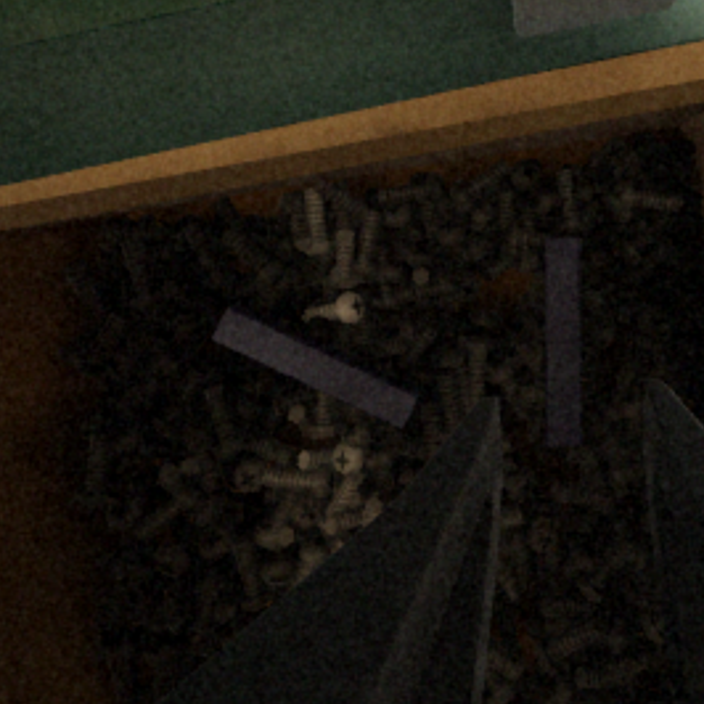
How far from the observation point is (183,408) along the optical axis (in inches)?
7.18

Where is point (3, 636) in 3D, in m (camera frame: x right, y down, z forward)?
(-0.062, 0.052, 0.177)

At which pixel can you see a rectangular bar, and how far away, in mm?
(557,385), 152 mm

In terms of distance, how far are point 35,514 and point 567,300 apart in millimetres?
131

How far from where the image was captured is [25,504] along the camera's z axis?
18.2cm

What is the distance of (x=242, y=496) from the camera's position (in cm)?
20.9

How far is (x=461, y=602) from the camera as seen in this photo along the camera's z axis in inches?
3.94

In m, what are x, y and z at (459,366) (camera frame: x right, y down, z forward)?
(0.031, 0.001, 0.166)

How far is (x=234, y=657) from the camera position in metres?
0.064

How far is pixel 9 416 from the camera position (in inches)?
7.03

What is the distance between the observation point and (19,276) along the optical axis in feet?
0.590

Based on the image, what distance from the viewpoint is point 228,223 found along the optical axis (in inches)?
6.88

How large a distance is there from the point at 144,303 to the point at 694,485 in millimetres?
141
